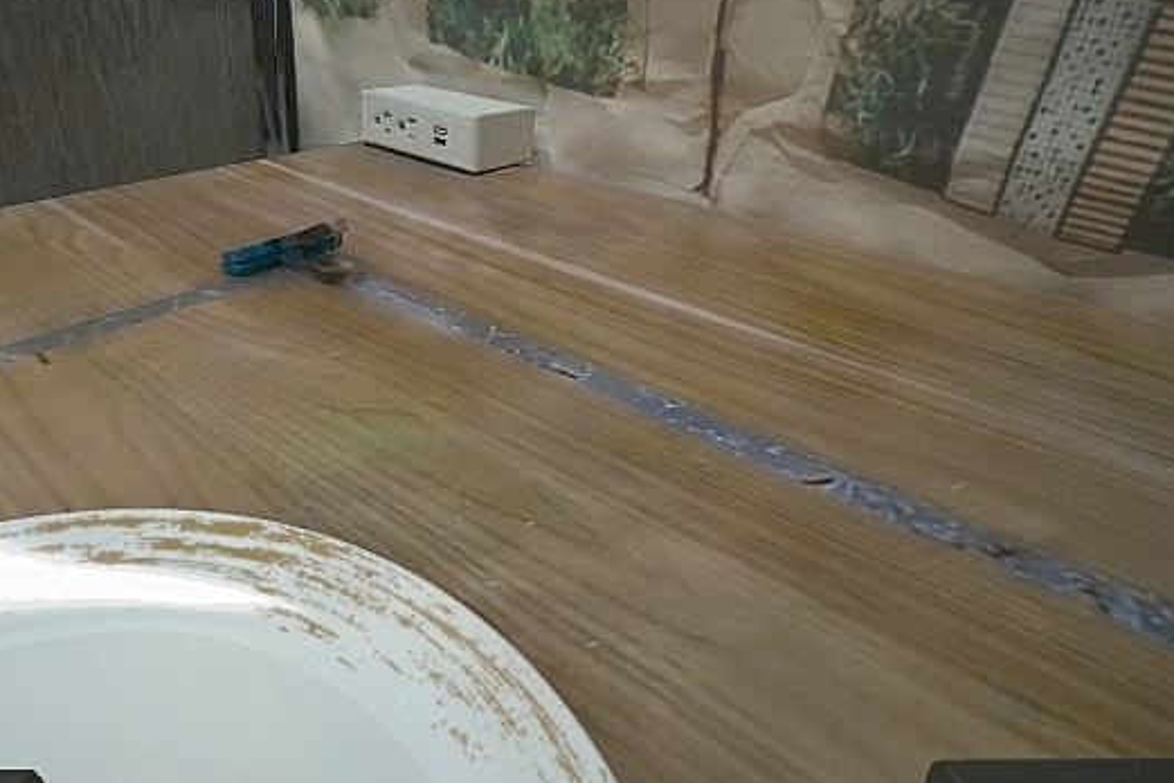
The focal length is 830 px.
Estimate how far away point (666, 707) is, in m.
0.21
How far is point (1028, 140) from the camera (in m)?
0.44
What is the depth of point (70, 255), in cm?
47.9
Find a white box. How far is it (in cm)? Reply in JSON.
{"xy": [396, 113], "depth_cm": 69.0}
